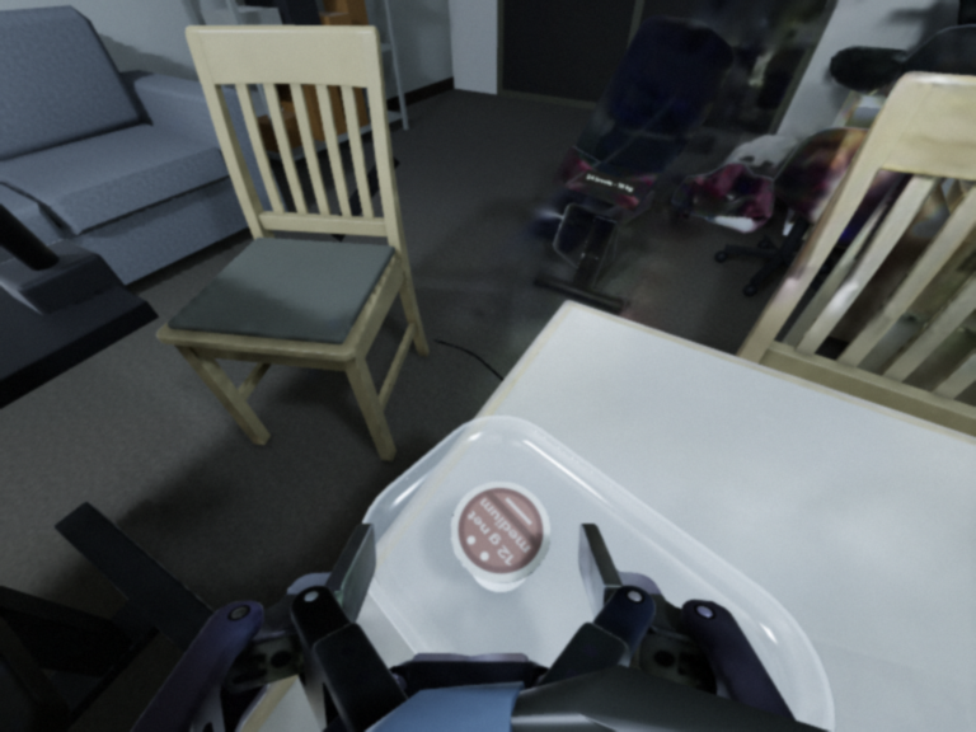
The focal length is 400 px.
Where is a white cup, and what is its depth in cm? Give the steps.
Location: (517, 544)
Edge pixels: (466, 495), (534, 569)
Apparent size = √((534 − 466)² + (569 − 495)²) = 100 px
Actual size ≈ 4.9 cm
Depth = focal length × actual size ÷ apparent size = 400 × 4.9 ÷ 100 = 19.6 cm
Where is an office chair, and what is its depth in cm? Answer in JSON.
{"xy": [807, 176], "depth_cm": 137.2}
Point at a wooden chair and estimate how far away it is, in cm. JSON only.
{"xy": [934, 149], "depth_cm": 48.3}
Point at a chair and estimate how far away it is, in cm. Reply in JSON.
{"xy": [348, 298], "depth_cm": 88.4}
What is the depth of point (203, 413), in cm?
125.4
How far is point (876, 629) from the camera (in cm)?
20.8
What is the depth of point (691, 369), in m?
0.336
